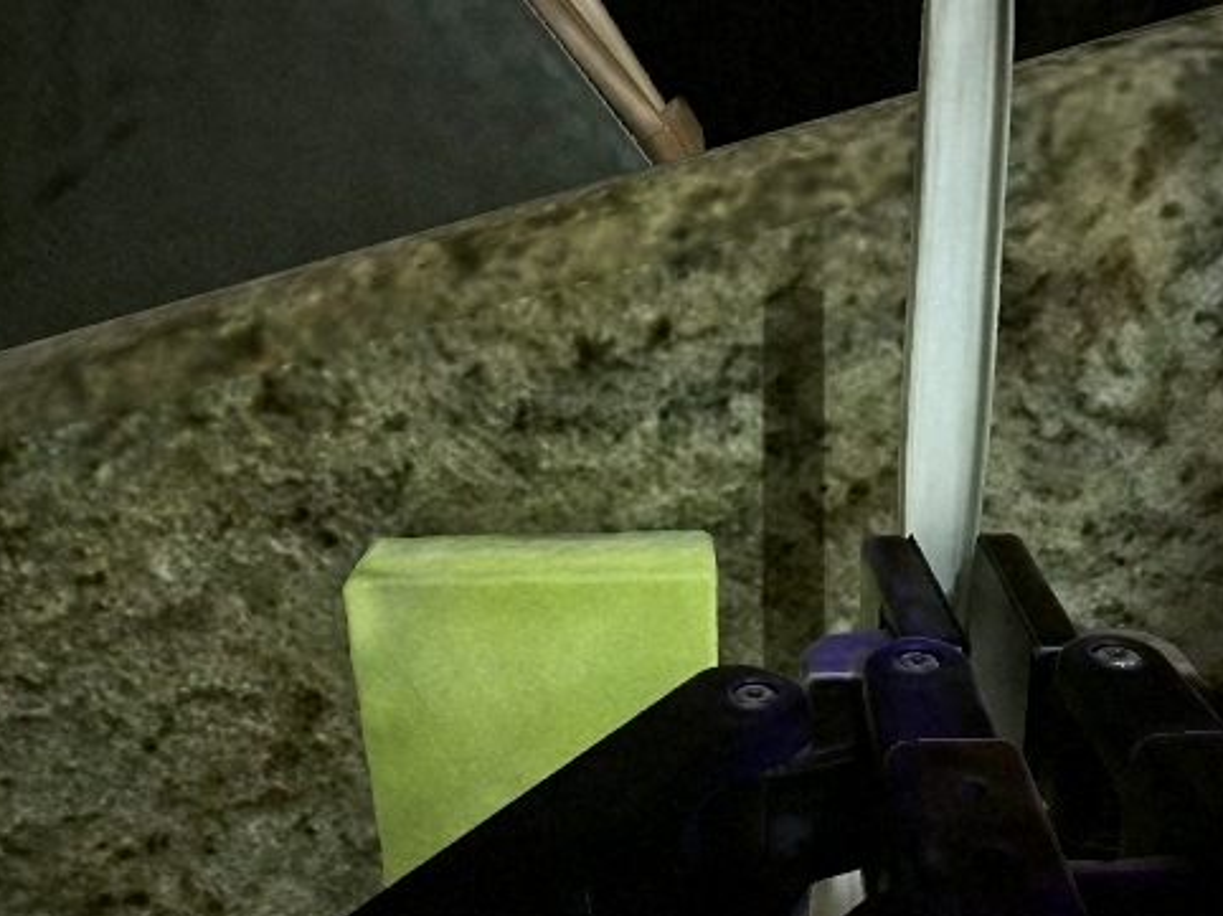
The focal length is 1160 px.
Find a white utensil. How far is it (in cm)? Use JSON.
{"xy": [945, 452], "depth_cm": 16.2}
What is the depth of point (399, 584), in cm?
20.9
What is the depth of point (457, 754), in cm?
22.2
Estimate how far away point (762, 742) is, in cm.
11.3
